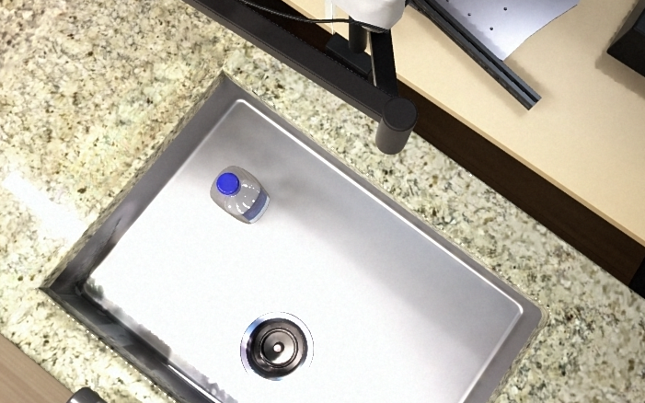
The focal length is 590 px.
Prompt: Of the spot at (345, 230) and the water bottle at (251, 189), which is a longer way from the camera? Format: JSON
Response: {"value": "spot at (345, 230)"}

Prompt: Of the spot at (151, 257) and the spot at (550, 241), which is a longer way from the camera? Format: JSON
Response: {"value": "spot at (151, 257)"}

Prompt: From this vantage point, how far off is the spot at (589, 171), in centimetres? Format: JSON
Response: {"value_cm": 84.4}

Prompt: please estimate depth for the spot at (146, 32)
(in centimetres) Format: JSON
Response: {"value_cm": 84.2}

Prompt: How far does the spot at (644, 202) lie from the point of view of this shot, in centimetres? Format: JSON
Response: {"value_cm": 83.5}

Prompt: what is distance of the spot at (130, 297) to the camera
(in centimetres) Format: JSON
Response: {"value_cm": 95.5}

